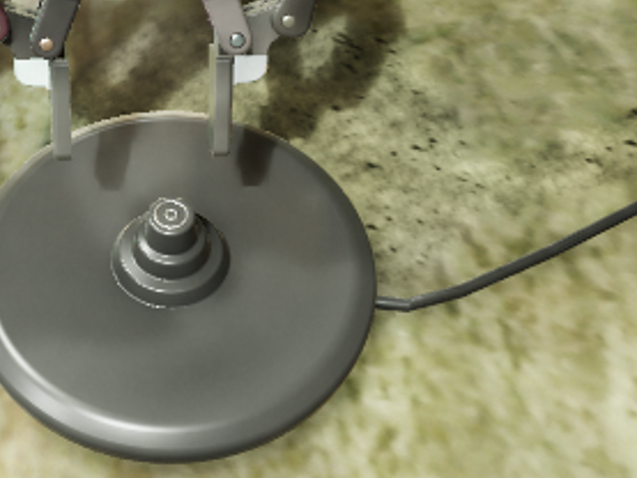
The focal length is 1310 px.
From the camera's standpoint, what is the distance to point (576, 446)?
494 millimetres

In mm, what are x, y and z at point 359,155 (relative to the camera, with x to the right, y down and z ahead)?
(18, -36, 564)

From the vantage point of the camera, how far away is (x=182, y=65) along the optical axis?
0.585m

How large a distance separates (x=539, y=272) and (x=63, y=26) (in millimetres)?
218

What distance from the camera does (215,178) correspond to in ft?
1.743

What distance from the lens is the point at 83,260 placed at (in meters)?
0.502

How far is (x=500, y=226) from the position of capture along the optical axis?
54.9cm

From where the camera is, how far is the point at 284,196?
0.529 meters

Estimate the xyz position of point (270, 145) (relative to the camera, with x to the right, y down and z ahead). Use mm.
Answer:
(-20, -39, 544)

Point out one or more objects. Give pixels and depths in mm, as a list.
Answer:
- gray kettle stand (194, 311): 494 mm

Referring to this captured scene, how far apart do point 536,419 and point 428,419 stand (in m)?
0.040

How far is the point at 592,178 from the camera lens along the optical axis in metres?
0.568

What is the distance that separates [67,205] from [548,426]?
0.202m

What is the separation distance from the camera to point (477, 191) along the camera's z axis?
558mm
